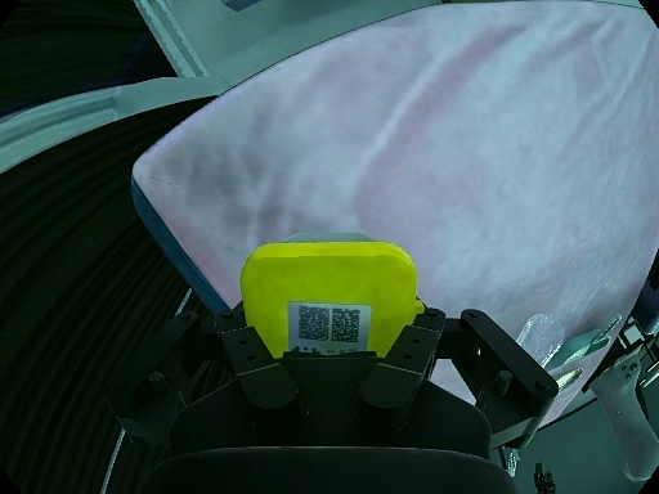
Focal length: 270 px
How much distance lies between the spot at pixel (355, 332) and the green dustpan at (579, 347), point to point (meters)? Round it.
0.50 m
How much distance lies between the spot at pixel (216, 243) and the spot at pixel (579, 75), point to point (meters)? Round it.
0.36 m
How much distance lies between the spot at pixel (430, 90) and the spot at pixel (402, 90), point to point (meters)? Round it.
0.02 m
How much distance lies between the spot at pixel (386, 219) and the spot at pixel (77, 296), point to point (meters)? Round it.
0.41 m
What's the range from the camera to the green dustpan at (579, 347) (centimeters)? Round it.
31 cm
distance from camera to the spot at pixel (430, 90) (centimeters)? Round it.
16 cm
